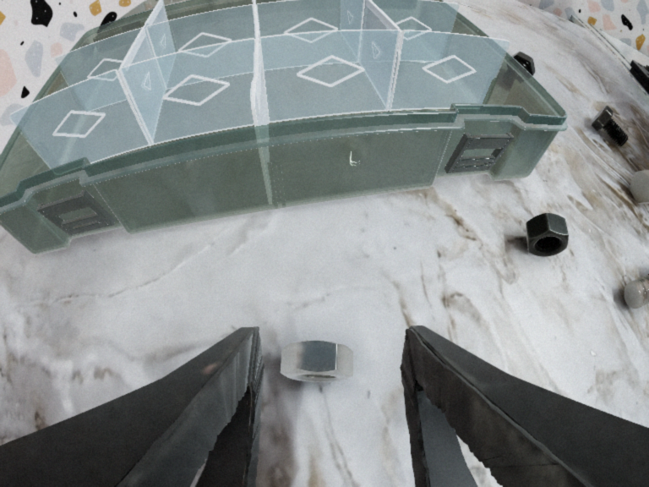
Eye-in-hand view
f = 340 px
Input: Determine if the black nut at [553, 231] is positioned left of the end effector. (yes/no)
Output: No.
Input: How far should you strafe to line up with the grey compartment container at [155, 93] in m?
Output: 0.090 m to the left.
Input: the silver nut at [326, 363] relative to the jaws, all three axes please
Report lengths in m.
Output: 0.002 m to the left, 0.019 m down, 0.016 m forward.
Input: Seen from my wrist camera, is the grey compartment container at [155, 93] above or below my line, and how far in m?
Output: 0.070 m up.
Input: Which way in the onboard image, up or down, gets the tool pointing at the black nut at [553, 231]?
Output: Up.
